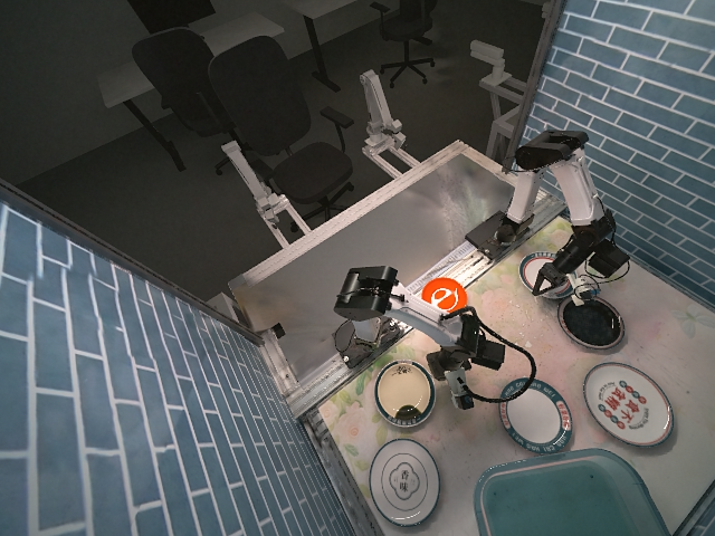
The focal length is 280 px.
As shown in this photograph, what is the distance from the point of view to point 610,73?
27.24 inches

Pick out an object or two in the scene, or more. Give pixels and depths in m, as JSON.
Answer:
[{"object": "black plate", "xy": [607, 331], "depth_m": 0.762}, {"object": "cream plate", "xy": [400, 382], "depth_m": 0.824}, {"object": "white plate", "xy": [537, 419], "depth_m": 0.703}]

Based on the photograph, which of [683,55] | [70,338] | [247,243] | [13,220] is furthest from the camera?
[247,243]

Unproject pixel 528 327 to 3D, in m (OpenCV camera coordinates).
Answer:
(0.548, 0.188, 0.827)

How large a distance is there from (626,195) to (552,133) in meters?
0.427

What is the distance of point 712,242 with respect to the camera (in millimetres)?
690

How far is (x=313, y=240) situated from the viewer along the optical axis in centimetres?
119.5

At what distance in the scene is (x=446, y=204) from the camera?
114.1 centimetres

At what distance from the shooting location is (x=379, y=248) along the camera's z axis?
110.0 centimetres

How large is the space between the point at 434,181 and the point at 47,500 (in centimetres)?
128.3

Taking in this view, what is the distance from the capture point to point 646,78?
63.5cm

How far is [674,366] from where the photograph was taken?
0.691 meters

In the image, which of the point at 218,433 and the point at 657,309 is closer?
the point at 218,433

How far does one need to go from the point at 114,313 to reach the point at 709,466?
128.0 cm

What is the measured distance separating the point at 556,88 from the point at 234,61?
153.8cm

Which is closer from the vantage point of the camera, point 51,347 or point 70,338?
point 51,347

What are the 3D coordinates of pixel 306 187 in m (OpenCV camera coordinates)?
(-0.298, -0.513, 1.801)

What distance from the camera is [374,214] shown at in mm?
1193
